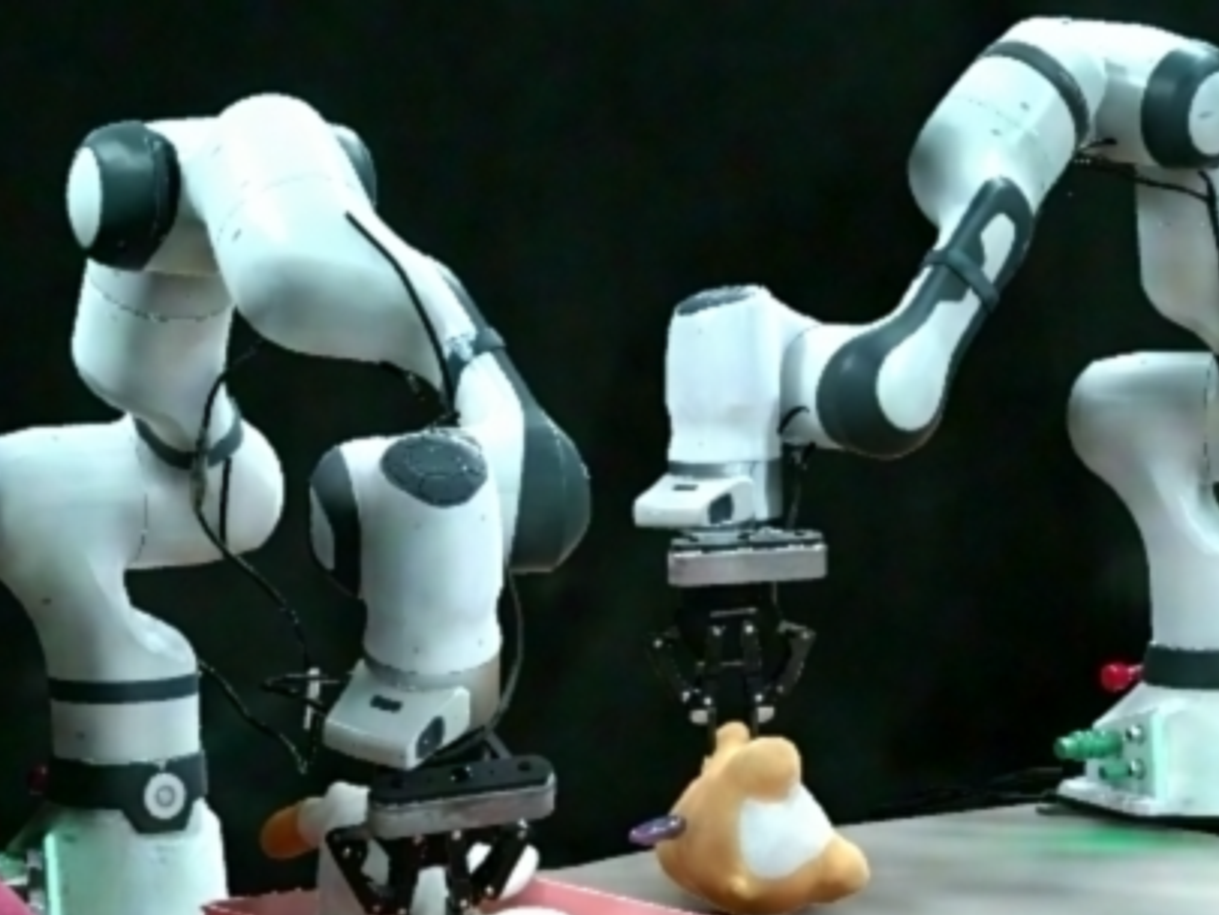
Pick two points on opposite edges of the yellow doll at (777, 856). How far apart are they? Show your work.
Physical span ~ 14.2 cm
Edges: (698, 778), (826, 905)
Span in the image = sqrt((826 - 698)**2 + (905 - 778)**2) = 180 px
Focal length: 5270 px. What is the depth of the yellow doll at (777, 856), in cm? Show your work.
Depth = focal length * physical span / span in the image = 5270 * 14.2 / 180 = 415.7 cm
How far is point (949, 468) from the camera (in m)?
4.61
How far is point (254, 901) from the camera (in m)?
3.65
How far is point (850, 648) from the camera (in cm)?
456.5
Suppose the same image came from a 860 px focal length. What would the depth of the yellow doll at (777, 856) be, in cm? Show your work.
Depth = focal length * physical span / span in the image = 860 * 14.2 / 180 = 67.8 cm
